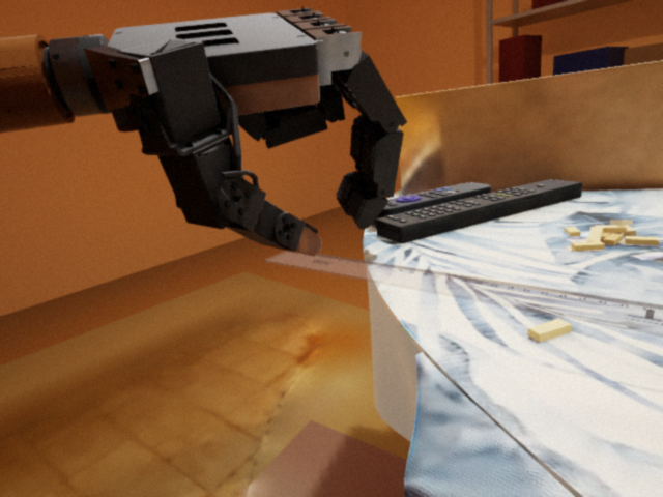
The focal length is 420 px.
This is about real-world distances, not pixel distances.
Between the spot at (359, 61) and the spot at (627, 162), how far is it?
It's about 13.5 in.
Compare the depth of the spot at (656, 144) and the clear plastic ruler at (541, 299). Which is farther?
The more distant is the spot at (656, 144).
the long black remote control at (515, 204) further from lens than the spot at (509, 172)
no
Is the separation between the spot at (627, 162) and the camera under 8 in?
no
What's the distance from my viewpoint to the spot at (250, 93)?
That's 9.4 in.
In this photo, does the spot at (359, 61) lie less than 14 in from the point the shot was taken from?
yes
